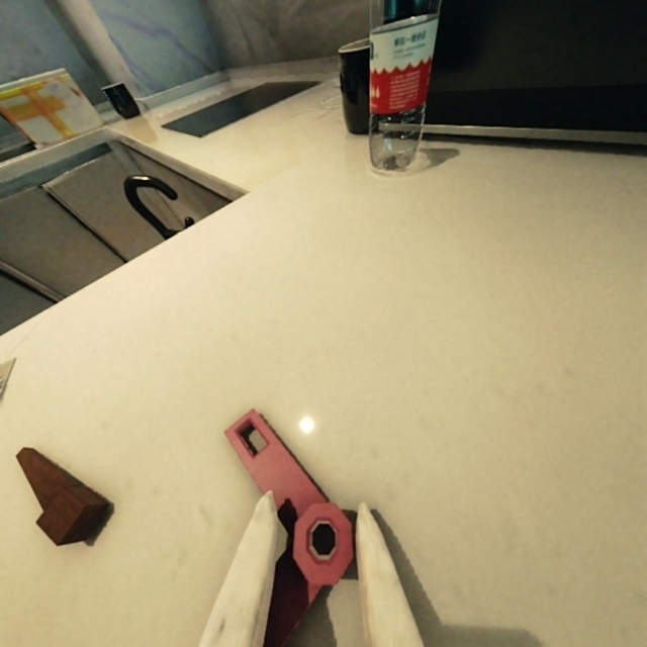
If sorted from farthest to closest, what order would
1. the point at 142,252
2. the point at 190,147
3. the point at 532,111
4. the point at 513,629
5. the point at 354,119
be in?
the point at 142,252
the point at 190,147
the point at 354,119
the point at 532,111
the point at 513,629

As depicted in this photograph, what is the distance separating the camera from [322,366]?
0.500 ft

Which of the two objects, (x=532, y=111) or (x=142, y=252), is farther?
(x=142, y=252)

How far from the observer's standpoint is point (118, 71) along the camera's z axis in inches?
41.57

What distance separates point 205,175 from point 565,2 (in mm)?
506

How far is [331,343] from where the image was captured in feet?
0.53

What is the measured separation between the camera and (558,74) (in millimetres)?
220

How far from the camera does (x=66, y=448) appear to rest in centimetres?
15.0

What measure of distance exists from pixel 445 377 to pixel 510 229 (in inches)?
6.31

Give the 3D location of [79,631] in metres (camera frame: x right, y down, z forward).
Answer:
(-0.111, 0.139, 0.100)

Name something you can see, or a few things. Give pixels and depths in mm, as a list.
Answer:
- bell crank (293, 493): 106 mm
- brown tapered bar (69, 526): 110 mm
- black cup (124, 106): 935 mm
- white rectangular box (48, 108): 857 mm
- clear water bottle (398, 73): 218 mm

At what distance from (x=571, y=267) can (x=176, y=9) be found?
1753mm

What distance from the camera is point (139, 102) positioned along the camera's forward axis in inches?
41.27

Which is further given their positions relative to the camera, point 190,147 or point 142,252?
point 142,252

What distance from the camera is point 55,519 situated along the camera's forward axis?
11.3 cm

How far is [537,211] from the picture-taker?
0.20 meters

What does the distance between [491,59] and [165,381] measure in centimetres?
45.6

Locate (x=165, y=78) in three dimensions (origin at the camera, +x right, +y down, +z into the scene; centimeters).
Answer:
(-74.6, -115.6, 103.8)
